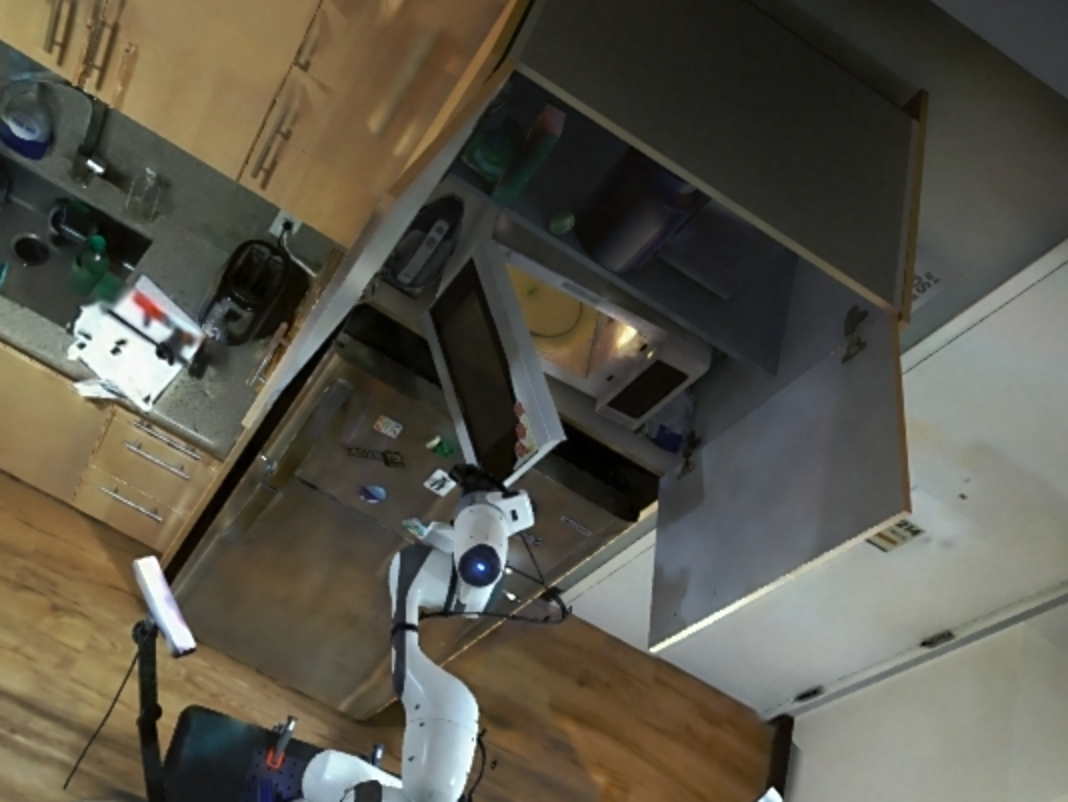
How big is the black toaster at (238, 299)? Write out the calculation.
Physical span ≈ 31.0 cm
Edge pixels: (212, 339), (274, 246)
Span in pixels = √((274 - 212)² + (339 - 246)²) = 112 px
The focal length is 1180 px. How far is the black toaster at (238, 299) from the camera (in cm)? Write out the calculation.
Depth = focal length · physical span / span in pixels = 1180 · 31.0 / 112 = 326.6 cm
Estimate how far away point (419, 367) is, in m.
2.48
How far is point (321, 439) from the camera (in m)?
2.64
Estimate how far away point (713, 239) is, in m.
2.25
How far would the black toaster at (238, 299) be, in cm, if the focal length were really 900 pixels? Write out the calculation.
Depth = focal length · physical span / span in pixels = 900 · 31.0 / 112 = 249.1 cm
